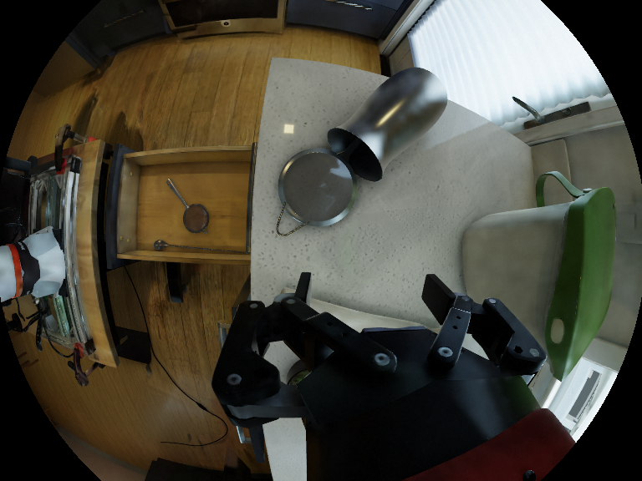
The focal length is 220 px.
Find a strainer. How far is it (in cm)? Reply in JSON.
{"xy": [196, 217], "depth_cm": 50.3}
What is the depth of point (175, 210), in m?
0.51
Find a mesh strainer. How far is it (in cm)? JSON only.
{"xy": [311, 180], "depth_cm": 20.8}
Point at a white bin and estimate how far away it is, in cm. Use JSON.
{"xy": [568, 248], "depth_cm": 11.5}
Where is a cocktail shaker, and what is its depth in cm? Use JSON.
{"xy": [408, 120], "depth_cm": 20.2}
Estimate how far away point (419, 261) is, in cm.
30.1
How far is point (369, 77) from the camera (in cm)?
27.0
